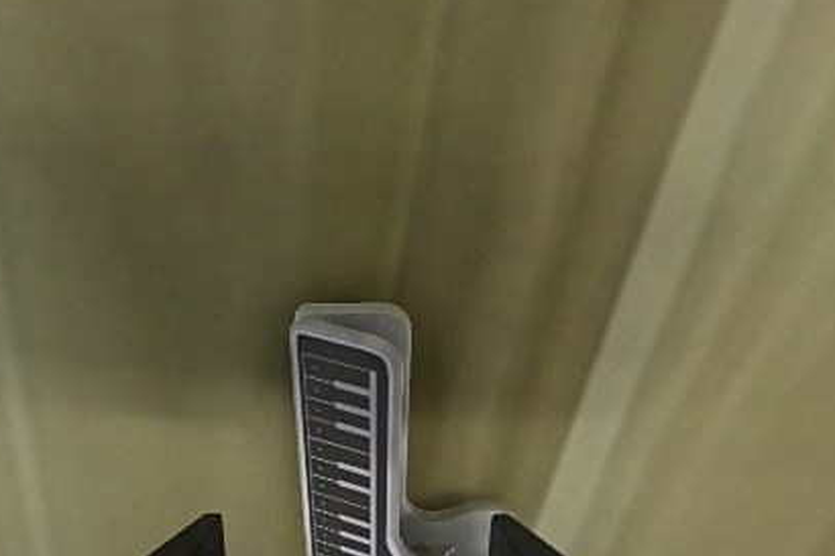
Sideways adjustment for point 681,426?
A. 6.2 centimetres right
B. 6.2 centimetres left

A.

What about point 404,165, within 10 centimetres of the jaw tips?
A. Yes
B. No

A.

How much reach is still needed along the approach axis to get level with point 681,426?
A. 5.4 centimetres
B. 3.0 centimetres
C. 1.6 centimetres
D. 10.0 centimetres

B.

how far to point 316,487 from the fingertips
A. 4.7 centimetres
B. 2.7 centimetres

B.

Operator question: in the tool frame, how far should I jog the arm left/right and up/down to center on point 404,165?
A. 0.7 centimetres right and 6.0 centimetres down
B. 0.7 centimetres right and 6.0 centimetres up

B.

